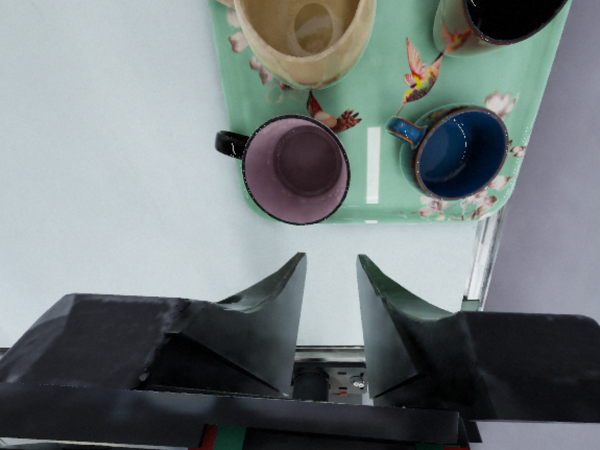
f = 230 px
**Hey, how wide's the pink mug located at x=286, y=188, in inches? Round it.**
3

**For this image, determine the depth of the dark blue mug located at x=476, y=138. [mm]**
240

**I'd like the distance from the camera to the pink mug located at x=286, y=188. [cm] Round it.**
27

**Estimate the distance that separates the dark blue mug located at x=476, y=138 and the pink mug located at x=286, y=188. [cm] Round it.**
21

